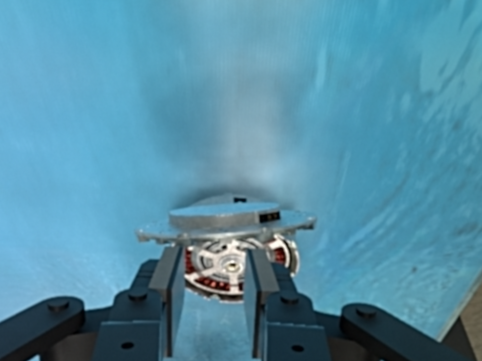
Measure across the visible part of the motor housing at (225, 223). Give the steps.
Real size ≈ 4.2 cm
Endpoints: (220, 250), (232, 194)
Apparent size = √((232 − 220)² + (250 − 194)²) = 57 px
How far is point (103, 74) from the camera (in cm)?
25.2
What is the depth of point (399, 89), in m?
0.26
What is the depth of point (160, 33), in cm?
23.5
